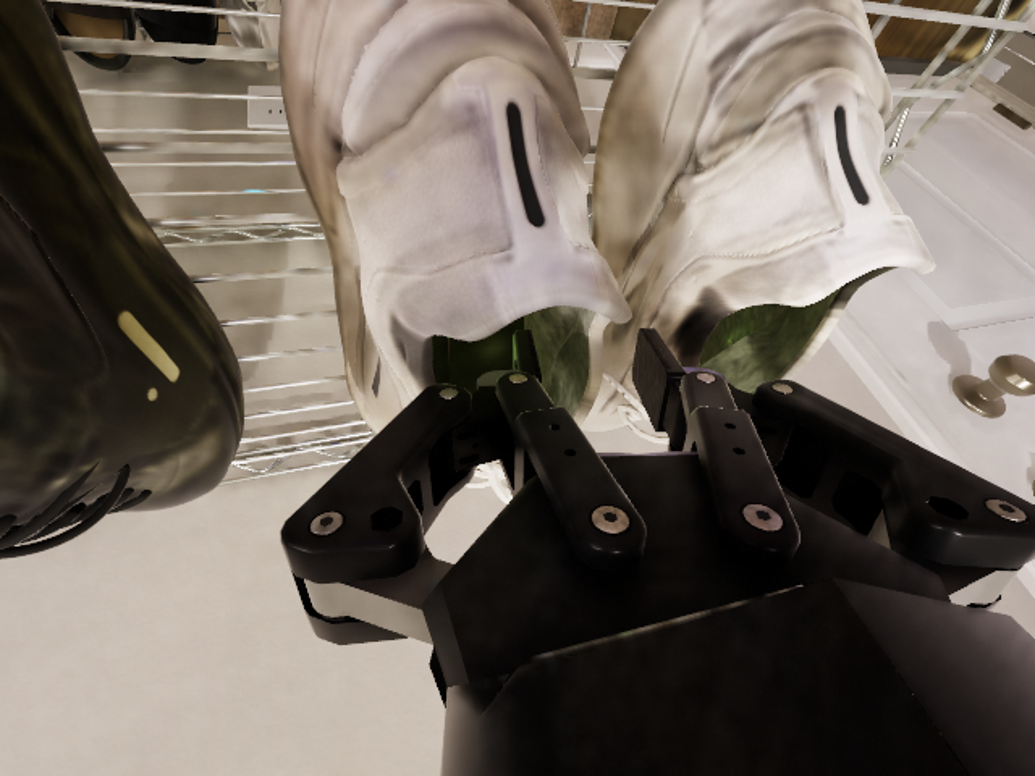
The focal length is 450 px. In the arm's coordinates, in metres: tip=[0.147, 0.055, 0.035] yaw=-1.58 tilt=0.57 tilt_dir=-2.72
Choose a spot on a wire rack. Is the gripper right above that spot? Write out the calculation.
Wire rack: pixel (972, 20)
Spot straight below the gripper: (573, 331)
Error right in the image ≈ 0.212 m
Error up in the image ≈ 0.054 m
Image right, in the arm's axes = (cos(yaw), sin(yaw)) = (cos(-1.58), sin(-1.58)) = (-0.009, -1.000)
Image up, in the arm's axes = (-sin(yaw), cos(yaw)) = (1.000, -0.009)
Move = error right * image right + error up * image up = 0.212 * (-0.009, -1.000) + 0.054 * (1.000, -0.009) = (0.052, -0.212) m
New position = tip + move = (0.147, 0.055) + (0.052, -0.212) = (0.199, -0.157) m
Distance to move = sqrt(0.052^2 + (-0.212)^2) = 0.218 m
Lined up (within 0.02 m)? 0.218 >= 0.02, so no
